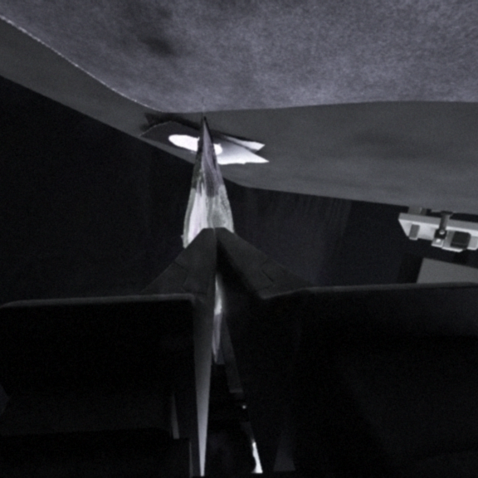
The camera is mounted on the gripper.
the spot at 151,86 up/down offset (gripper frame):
Up 2.0 in
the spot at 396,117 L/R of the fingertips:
Right
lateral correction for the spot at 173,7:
Left
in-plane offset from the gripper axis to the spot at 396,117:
Right 6.2 in; up 1.1 in
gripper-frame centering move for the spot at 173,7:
Left 0.7 in; up 3.6 in
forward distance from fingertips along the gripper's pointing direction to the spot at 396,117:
5.7 in
